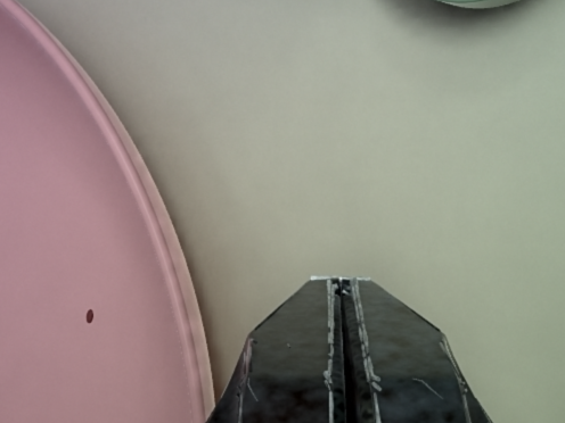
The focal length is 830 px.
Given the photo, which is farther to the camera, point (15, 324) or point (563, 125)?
point (15, 324)

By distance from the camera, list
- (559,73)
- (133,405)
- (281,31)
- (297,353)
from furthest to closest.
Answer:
(133,405) > (281,31) > (559,73) > (297,353)

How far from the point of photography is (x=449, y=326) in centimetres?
13.5

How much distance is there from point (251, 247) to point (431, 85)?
0.046 meters

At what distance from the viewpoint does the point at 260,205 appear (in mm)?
153

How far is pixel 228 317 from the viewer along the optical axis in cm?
16.0

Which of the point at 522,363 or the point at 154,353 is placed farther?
the point at 154,353

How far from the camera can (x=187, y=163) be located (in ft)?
0.528

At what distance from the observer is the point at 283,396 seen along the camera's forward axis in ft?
0.215

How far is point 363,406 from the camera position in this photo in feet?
0.217

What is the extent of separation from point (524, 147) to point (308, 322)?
0.060m

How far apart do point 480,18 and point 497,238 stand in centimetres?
3.4

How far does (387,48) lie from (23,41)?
0.074 meters

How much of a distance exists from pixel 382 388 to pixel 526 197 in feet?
0.226

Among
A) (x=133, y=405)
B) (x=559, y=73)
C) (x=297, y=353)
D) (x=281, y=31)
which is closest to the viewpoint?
(x=297, y=353)

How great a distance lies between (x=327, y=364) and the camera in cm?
7.0

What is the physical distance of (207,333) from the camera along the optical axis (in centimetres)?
16.3

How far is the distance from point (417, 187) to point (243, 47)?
0.138ft

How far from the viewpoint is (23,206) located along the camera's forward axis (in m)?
0.179

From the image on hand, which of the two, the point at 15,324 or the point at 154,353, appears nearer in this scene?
the point at 154,353

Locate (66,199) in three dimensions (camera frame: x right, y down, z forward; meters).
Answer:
(-0.044, -0.002, 0.172)

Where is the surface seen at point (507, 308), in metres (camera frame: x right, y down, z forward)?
(0.036, 0.015, 0.130)

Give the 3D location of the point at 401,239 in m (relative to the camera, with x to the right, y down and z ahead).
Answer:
(0.020, 0.005, 0.138)
